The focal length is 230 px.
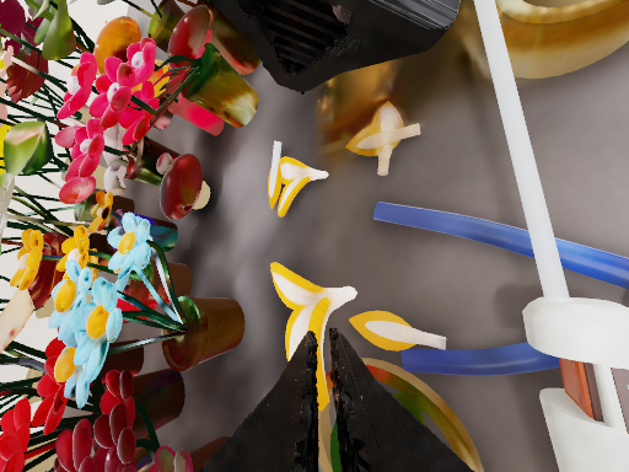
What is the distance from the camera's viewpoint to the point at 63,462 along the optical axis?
0.131 m

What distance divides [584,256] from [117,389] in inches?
10.52

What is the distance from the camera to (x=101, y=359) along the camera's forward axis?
0.104 meters

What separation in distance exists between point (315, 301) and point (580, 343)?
9.5cm

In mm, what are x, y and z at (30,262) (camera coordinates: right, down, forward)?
(-192, 18, 156)

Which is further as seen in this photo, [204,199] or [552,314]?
[204,199]

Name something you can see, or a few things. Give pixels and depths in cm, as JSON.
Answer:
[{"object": "blue daisy bouquet", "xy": [187, 328], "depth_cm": 17.6}, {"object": "blue curved tube", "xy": [488, 363], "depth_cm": 11.0}, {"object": "white hot glue gun", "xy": [595, 401], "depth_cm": 7.8}, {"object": "loose petal", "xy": [275, 172], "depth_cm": 19.2}]

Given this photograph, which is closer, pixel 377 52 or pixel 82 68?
pixel 377 52

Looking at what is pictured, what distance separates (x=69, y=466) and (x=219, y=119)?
0.294 meters

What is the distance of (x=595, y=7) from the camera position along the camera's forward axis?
0.090 m

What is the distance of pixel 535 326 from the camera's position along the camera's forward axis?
0.089 meters

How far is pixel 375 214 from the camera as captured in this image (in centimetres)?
14.9

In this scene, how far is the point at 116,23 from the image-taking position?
0.197 m

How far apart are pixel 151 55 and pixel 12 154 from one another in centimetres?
16.3

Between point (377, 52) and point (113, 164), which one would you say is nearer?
point (377, 52)

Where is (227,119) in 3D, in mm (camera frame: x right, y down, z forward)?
(-89, -119, 237)

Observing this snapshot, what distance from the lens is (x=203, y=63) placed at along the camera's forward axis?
0.209 m

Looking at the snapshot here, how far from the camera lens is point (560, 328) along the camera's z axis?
8.2cm
